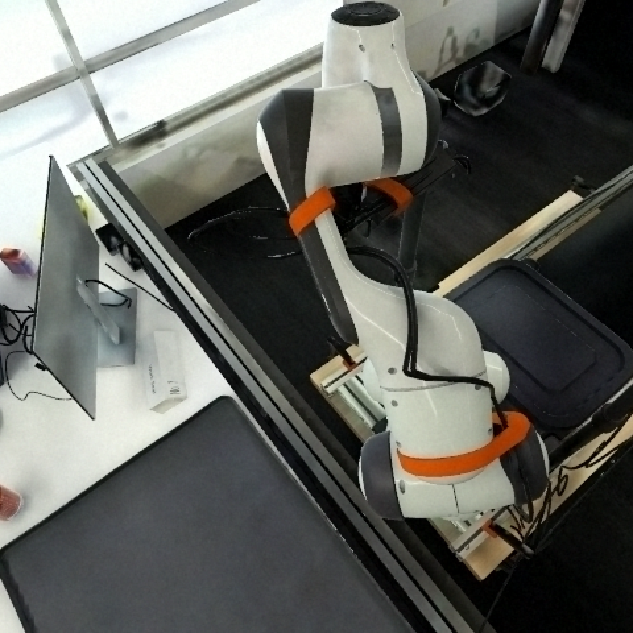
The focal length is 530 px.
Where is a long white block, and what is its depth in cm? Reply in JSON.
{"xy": [154, 350], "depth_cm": 140.0}
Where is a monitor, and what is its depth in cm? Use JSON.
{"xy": [86, 326], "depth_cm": 124.0}
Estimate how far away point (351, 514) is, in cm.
132.4
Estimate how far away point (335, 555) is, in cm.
113.8
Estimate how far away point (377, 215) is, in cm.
62.4
